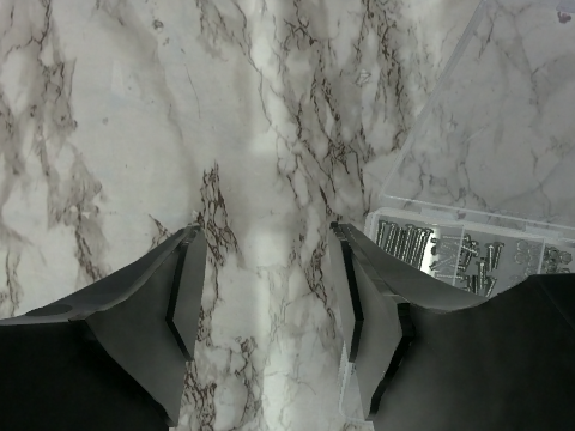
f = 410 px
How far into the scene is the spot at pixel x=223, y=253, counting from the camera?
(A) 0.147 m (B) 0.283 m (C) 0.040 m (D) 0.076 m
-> (B)
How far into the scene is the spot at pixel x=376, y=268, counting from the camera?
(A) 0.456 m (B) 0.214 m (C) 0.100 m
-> (C)
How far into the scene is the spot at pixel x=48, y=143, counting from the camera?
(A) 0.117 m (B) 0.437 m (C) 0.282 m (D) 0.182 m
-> (C)
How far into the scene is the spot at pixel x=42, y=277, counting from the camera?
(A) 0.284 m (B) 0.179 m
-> (A)
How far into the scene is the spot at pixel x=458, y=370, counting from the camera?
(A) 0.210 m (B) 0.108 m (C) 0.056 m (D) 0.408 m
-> (C)
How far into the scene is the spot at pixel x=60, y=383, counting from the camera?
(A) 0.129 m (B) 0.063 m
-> (B)
